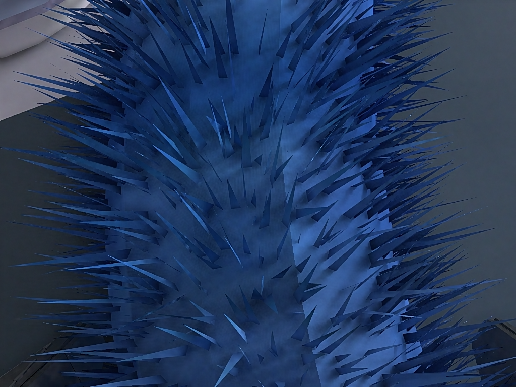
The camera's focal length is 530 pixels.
How far ahead of the fingertips is pixel (x=411, y=258), measured along the gripper's pointing direction, in centimetres? Digits only.
3.7
How far laterally do the gripper fingers have to travel to be aligned with pixel (x=411, y=258), in centimetres?
right by 4.0
side-to-side offset of pixel (x=513, y=224) from fingertips
Report lengths in centimetres.
right by 7.7
Gripper aimed at pixel (x=318, y=148), within 2 centimetres? Yes or no?
No
How far in the gripper's pointing direction does pixel (x=513, y=224) lie beyond the fingertips, in centimetres? Digits only.
5.1
